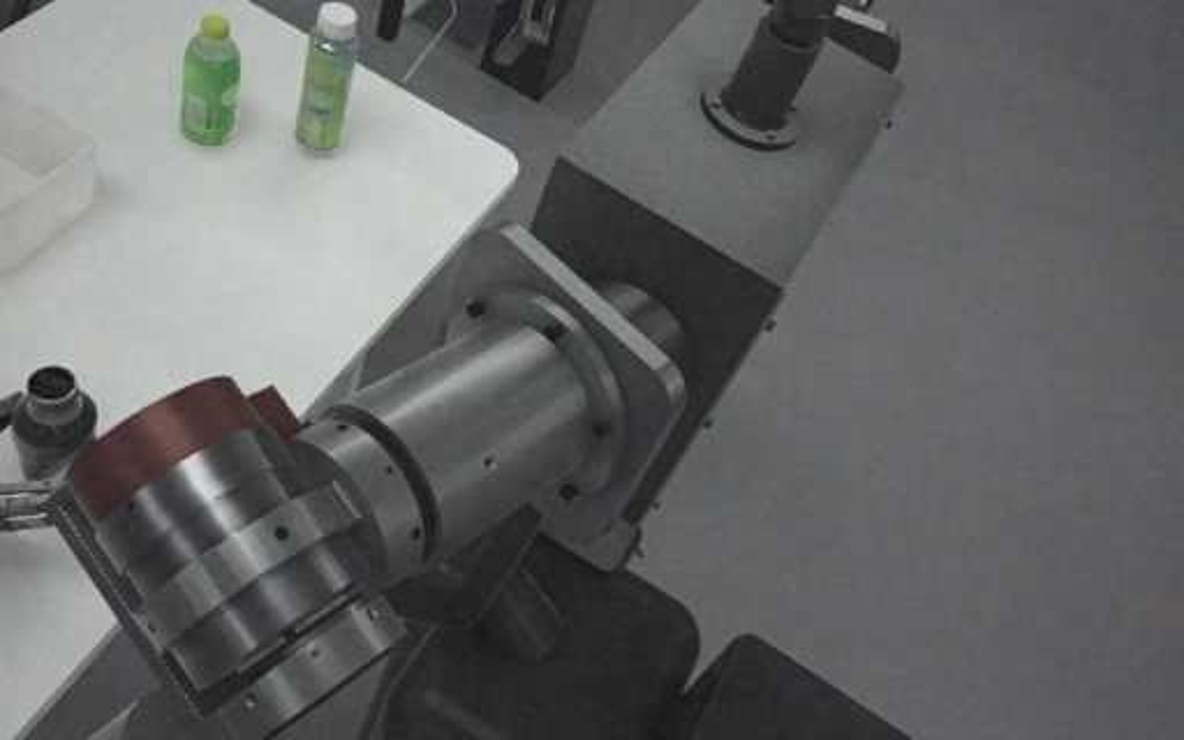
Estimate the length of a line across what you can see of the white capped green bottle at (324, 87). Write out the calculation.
Physical size ≈ 5.6 cm
Edges: (301, 84), (351, 92)
Size in pixels = sqrt((351 - 301)^2 + (92 - 84)^2) = 51 px
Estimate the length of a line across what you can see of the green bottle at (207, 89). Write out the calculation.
Physical size ≈ 6.3 cm
Edges: (180, 88), (240, 92)
Size in pixels = sqrt((240 - 180)^2 + (92 - 88)^2) = 60 px
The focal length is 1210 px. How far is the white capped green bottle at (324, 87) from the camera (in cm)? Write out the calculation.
Distance from the camera = focal length * physical size / size in pixels = 1210 * 5.6 / 51 = 132.9 cm
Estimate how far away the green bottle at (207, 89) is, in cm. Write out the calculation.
Distance from the camera = focal length * physical size / size in pixels = 1210 * 6.3 / 60 = 127.0 cm
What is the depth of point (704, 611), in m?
2.144
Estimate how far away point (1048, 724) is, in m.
2.219
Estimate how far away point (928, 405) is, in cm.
264.0
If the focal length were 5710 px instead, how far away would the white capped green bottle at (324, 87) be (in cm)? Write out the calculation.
Distance from the camera = focal length * physical size / size in pixels = 5710 * 5.6 / 51 = 627.0 cm
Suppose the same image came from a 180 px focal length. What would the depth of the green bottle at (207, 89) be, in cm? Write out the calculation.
Distance from the camera = focal length * physical size / size in pixels = 180 * 6.3 / 60 = 18.9 cm
